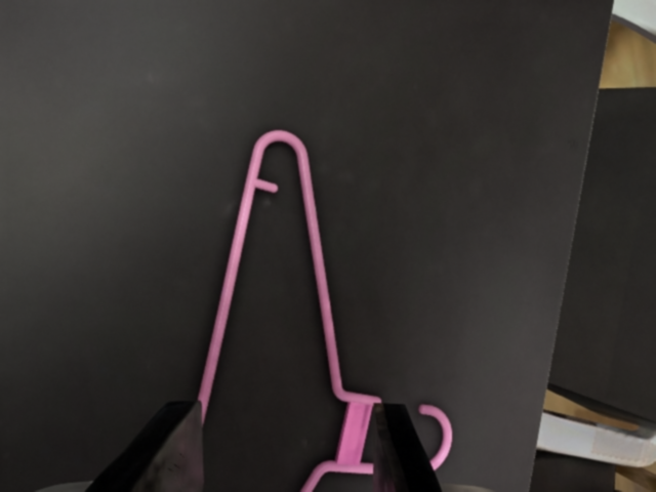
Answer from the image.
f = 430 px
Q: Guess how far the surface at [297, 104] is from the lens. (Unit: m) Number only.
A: 0.292
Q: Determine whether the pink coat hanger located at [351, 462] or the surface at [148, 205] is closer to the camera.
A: surface at [148, 205]
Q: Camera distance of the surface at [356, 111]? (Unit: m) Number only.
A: 0.308
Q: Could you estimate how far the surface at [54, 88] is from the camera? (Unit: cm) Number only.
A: 24.2
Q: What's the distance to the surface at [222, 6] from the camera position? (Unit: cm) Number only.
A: 27.3
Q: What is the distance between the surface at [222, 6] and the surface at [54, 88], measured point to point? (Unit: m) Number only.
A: 0.112
